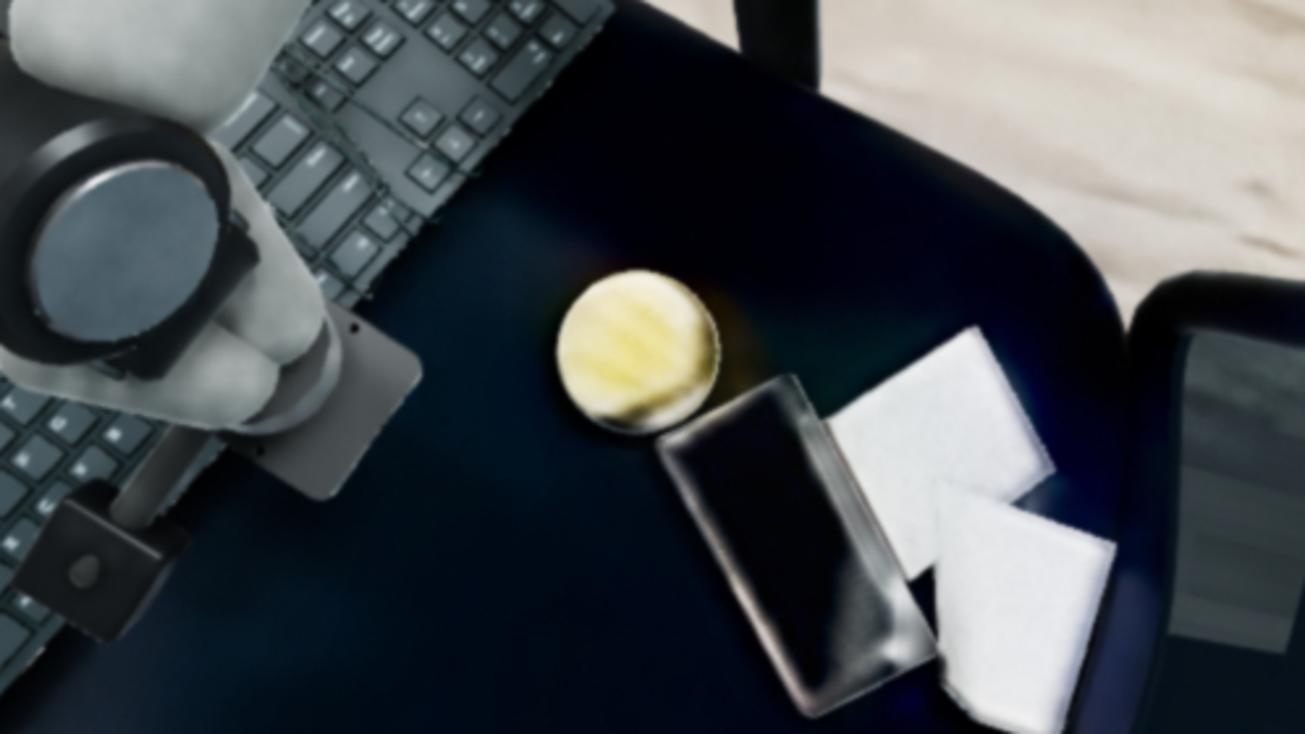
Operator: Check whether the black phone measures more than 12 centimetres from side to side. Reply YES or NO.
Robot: NO
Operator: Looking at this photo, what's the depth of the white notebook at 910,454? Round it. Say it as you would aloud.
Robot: Fifty-nine centimetres
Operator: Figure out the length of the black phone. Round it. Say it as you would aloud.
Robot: Sixteen centimetres
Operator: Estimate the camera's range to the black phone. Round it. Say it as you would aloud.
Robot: Fifty-six centimetres
